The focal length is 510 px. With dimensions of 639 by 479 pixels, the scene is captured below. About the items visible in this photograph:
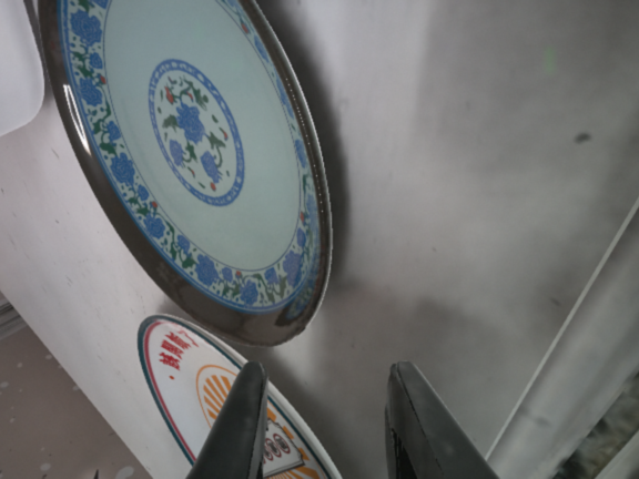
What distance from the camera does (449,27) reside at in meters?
0.103

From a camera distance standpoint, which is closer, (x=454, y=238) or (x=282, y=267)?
(x=454, y=238)

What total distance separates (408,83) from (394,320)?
7.2cm

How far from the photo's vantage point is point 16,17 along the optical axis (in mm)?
219

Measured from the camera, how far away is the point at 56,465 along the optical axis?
2.132 ft

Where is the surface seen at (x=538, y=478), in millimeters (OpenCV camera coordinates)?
(72, 79, 172)

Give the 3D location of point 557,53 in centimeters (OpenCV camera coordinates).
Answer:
(4.2, -3.3, 9.2)

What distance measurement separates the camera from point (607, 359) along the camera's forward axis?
135 mm

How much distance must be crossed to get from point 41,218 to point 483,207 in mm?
378

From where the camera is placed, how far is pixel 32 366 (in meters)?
0.756

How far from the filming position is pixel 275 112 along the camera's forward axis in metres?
0.143

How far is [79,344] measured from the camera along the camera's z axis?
1.706ft

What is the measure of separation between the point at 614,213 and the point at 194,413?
28.1 cm

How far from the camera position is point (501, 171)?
0.110 metres

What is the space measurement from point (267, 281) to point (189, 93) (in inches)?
2.76

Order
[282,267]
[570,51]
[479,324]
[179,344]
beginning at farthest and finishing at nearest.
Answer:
[179,344]
[282,267]
[479,324]
[570,51]
